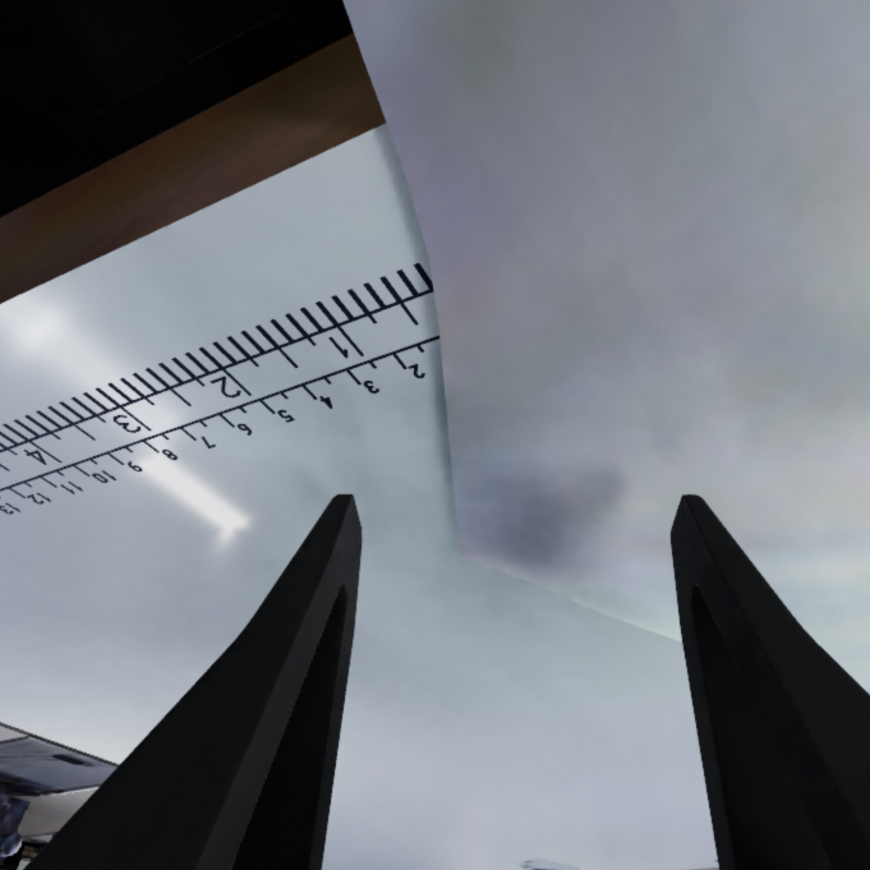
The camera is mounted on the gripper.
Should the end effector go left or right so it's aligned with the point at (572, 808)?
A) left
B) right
B
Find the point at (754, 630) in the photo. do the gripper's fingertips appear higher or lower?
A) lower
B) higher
B
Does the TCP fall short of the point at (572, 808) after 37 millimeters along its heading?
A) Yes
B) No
B
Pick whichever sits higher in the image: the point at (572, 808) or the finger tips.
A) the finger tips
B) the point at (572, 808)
A
